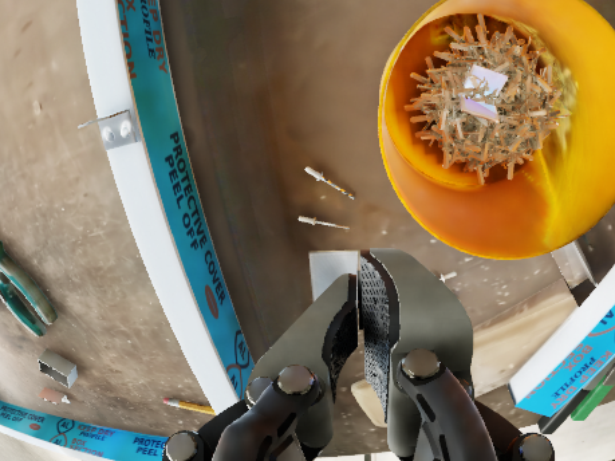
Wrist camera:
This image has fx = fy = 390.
Measured against the claw, the pale wood block at (x=544, y=316) lies right.
